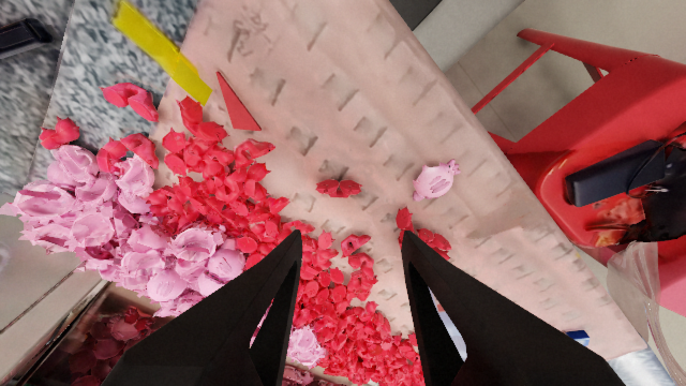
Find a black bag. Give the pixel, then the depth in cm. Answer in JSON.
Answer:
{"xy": [664, 209], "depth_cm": 44.3}

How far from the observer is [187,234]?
183 mm

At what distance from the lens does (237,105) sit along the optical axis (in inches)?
6.11

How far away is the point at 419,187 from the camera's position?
0.175m

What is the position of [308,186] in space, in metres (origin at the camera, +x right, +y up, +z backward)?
(-0.028, 0.006, -0.189)

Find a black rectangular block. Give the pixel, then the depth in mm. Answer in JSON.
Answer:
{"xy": [641, 168], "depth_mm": 392}

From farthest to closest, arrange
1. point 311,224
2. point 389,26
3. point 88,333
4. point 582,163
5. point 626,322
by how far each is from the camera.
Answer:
point 582,163, point 88,333, point 626,322, point 311,224, point 389,26

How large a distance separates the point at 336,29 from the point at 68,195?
240 mm

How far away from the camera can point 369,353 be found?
0.300 m

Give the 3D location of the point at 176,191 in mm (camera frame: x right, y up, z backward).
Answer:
(-127, 1, -180)

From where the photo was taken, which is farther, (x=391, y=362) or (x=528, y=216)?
(x=391, y=362)

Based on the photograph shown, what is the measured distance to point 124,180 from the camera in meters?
0.187

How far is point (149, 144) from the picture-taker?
6.68 inches

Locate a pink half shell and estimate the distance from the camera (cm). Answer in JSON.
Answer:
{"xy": [142, 178], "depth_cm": 19.3}

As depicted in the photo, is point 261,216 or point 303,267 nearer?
point 261,216

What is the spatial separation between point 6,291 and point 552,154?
2.338ft

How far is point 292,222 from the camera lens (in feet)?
0.665

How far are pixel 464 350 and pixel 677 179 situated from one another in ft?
1.832

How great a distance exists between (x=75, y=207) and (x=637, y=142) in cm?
75.9

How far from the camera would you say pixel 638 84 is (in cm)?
39.0
